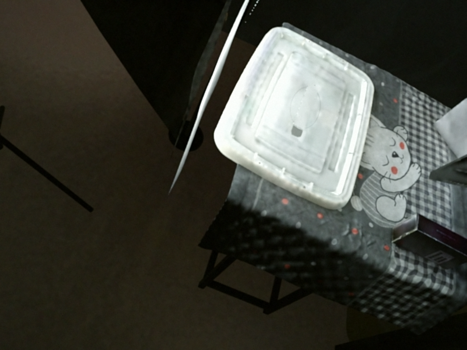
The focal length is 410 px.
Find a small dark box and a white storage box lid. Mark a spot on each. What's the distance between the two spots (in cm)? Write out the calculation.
Small dark box: at (424, 235), depth ≈ 68.9 cm
White storage box lid: at (310, 151), depth ≈ 75.6 cm
Difference in the image plane ≈ 23.1 cm
Depth difference = 75.6 - 68.9 = 6.7 cm
Straight-line distance = sqrt(difference in the image plane^2 + depth difference^2) = sqrt(23.1^2 + 6.7^2) = 24.1 cm
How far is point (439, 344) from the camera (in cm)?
99.2
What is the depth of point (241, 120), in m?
0.74
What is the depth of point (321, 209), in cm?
71.2
